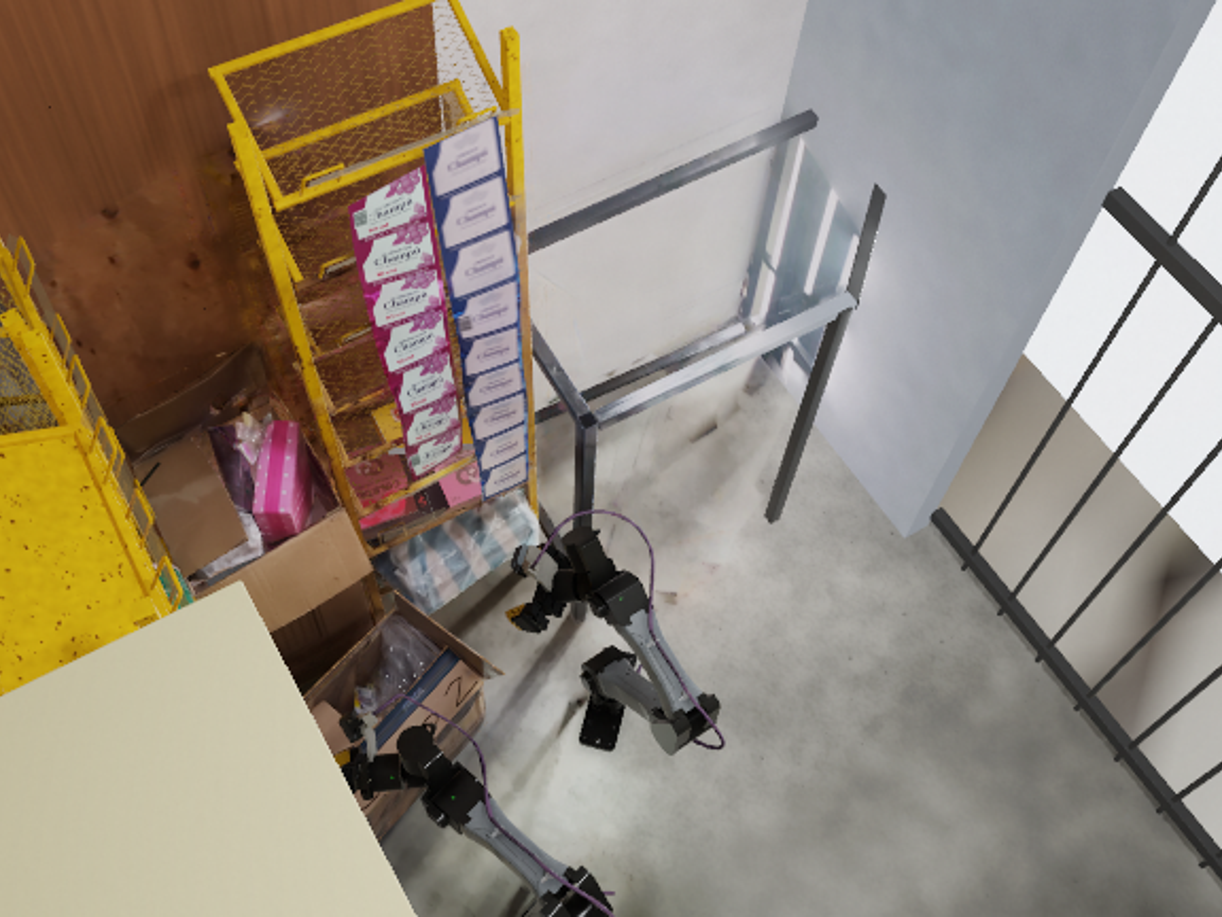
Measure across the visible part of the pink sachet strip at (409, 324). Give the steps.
Actual span: about 10.7 cm
Endpoints: (371, 330), (447, 319)
Span in pixels = sqrt((447 - 371)^2 + (330 - 319)^2) = 77 px
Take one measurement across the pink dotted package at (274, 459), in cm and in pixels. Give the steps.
Actual span: about 19.1 cm
Endpoints: (265, 416), (291, 536)
Span in pixels = sqrt((291 - 265)^2 + (536 - 416)^2) = 123 px
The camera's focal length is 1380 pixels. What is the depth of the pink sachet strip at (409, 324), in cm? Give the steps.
Distance = focal length * actual span / span in pixels = 1380 * 10.7 / 77 = 191.8 cm
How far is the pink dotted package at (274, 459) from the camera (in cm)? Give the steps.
Distance = focal length * actual span / span in pixels = 1380 * 19.1 / 123 = 214.3 cm
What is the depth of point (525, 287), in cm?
199.0
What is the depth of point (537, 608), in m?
2.340
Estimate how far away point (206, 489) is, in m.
2.167
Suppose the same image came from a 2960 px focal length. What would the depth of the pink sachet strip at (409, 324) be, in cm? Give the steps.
Distance = focal length * actual span / span in pixels = 2960 * 10.7 / 77 = 411.3 cm
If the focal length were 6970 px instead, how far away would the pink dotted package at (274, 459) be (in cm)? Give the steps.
Distance = focal length * actual span / span in pixels = 6970 * 19.1 / 123 = 1082.3 cm
